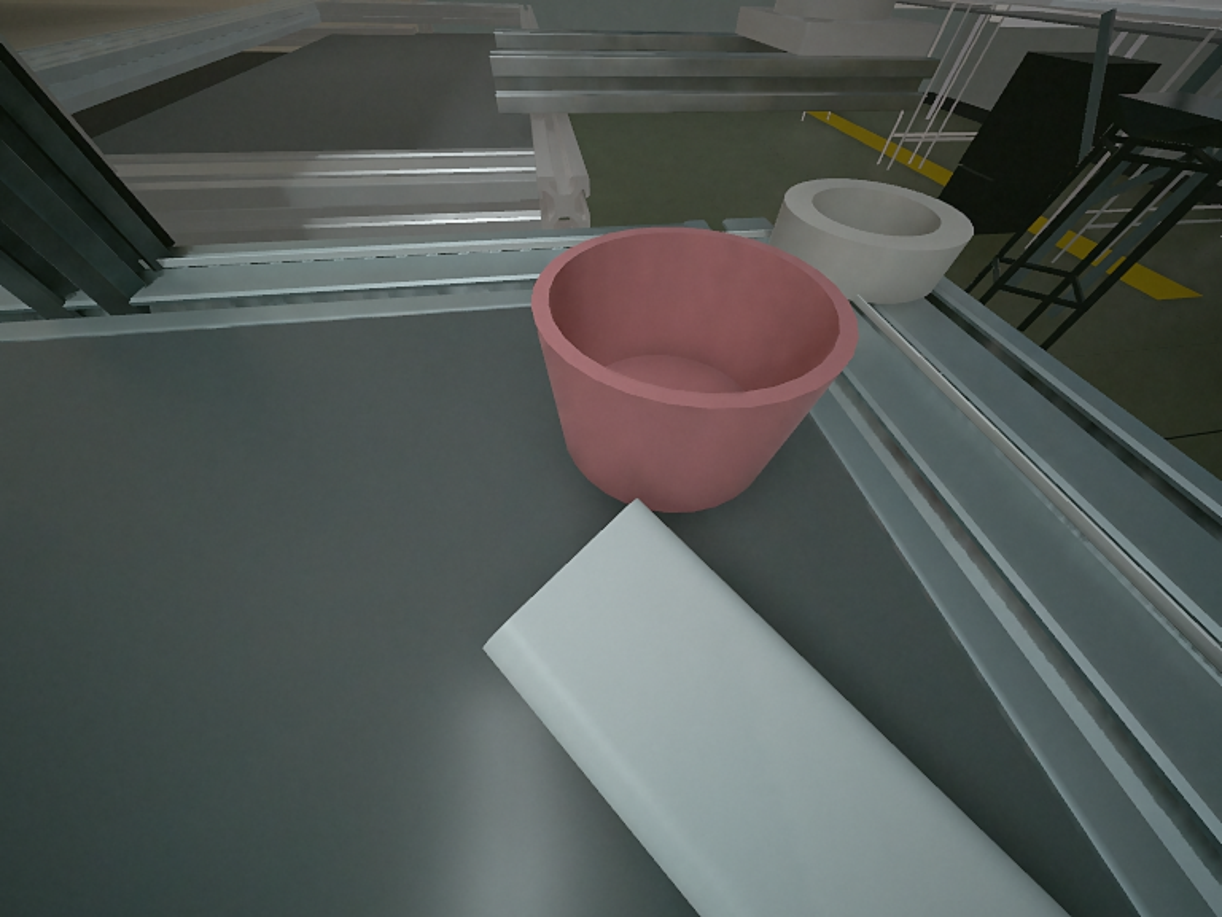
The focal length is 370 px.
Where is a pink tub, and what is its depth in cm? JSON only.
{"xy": [678, 339], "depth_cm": 10.4}
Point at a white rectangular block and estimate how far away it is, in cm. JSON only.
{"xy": [638, 693], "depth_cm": 3.0}
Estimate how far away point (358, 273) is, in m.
0.138
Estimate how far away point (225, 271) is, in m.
0.136
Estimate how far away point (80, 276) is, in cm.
11.7
